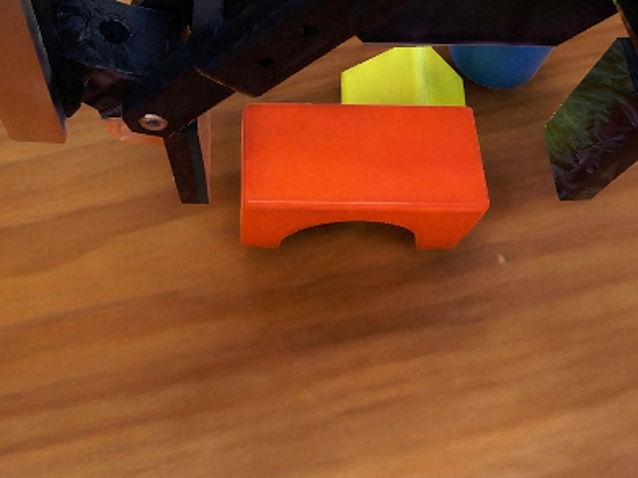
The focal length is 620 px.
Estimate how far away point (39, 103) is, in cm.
9.9
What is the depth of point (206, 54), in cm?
9.1
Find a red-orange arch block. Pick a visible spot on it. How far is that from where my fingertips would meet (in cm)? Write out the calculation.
Where the fingertips would meet: at (371, 190), depth ≈ 16.9 cm
Red-orange arch block: at (421, 163), depth ≈ 15.4 cm
Ahead = object depth − fingertip depth = 15.4 − 16.9 = -1.5 cm
Right of the fingertips ≈ 0.9 cm
Down from the fingertips ≈ -0.6 cm
Total distance = √(ahead² + right² + down²) = √((-1.5)² + 0.9² + (-0.6)²) = 1.8 cm
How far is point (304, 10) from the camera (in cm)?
7.9
